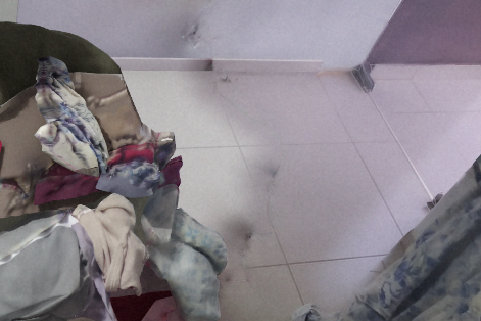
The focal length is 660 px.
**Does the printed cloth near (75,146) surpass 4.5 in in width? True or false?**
false

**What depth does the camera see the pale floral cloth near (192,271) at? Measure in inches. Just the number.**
39.3

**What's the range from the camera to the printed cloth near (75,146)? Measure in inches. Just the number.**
35.8

